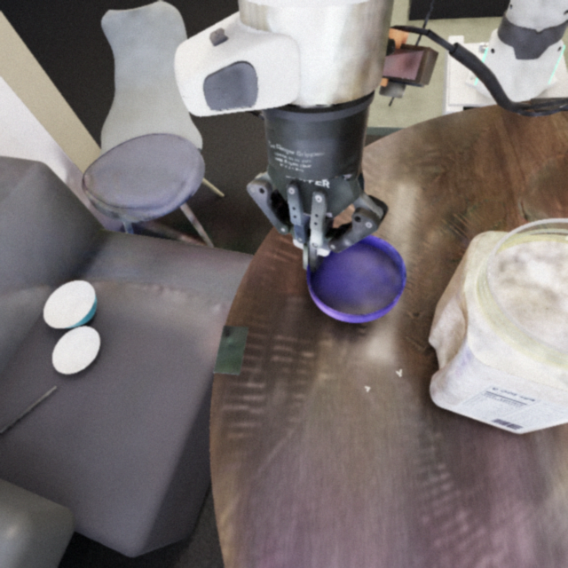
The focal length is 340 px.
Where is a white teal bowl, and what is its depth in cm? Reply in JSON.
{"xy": [74, 303], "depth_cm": 121.9}
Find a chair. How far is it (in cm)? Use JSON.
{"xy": [153, 110], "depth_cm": 167.2}
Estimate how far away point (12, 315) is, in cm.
113.3
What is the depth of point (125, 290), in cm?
122.5
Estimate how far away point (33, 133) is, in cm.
141.5
